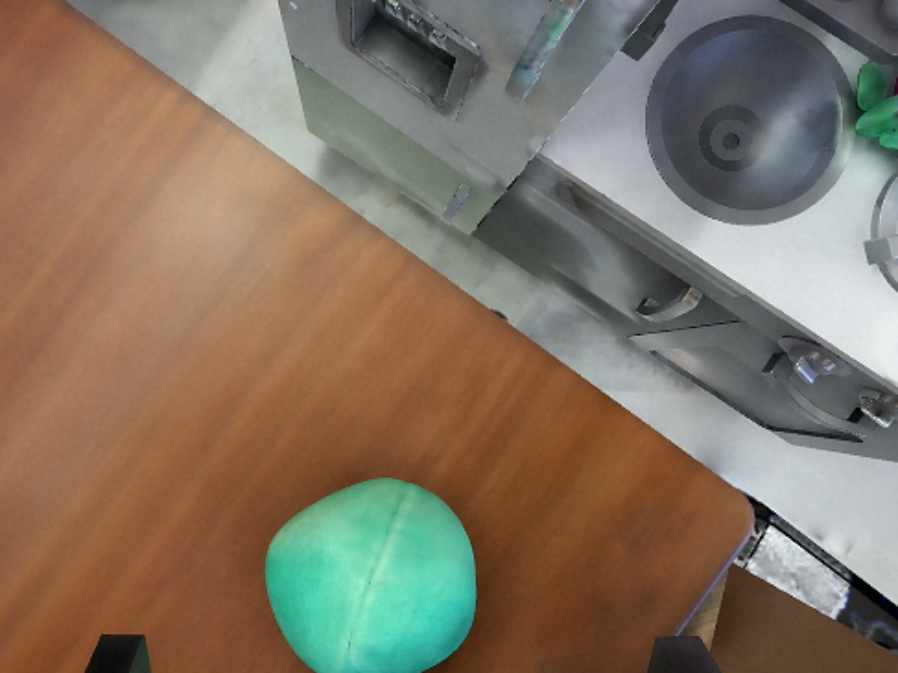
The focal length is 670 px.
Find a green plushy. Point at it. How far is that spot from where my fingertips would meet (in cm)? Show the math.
Where the fingertips would meet: pixel (395, 613), depth: about 13.0 cm
Green plushy: pixel (382, 554), depth: about 17.8 cm
Forward = object depth - fingertip depth = 17.8 - 13.0 = 4.8 cm
Right of the fingertips: about -0.1 cm
Down from the fingertips: about 0.2 cm
Straight-line distance = sqrt(forward^2 + right^2 + down^2) = sqrt(4.8^2 + (-0.1)^2 + 0.2^2) = 4.8 cm
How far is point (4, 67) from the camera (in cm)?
23.6
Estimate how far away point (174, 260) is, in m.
0.235
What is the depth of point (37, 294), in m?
0.235
